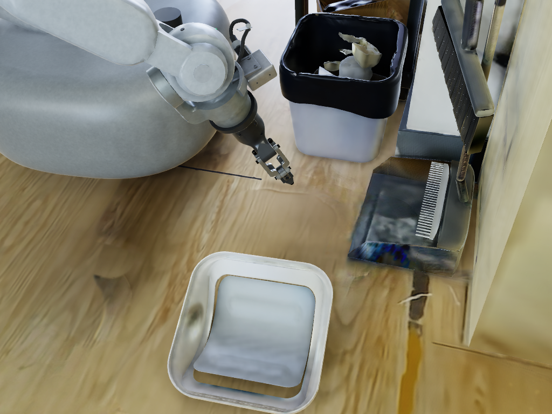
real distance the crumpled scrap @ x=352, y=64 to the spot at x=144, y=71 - 43.6 centimeters
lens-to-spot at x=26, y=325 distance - 104.6 centimeters
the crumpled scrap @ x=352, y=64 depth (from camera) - 122.2 centimeters
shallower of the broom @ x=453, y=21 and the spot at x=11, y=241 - the broom @ x=453, y=21
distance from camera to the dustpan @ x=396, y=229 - 115.1 centimeters
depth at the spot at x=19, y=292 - 109.7 centimeters
